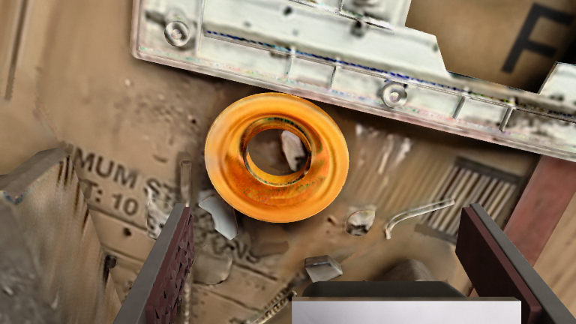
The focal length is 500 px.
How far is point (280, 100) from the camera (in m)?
0.22
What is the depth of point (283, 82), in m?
0.23
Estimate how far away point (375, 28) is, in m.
0.21
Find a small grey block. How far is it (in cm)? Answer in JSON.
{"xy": [315, 265], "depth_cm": 26.2}
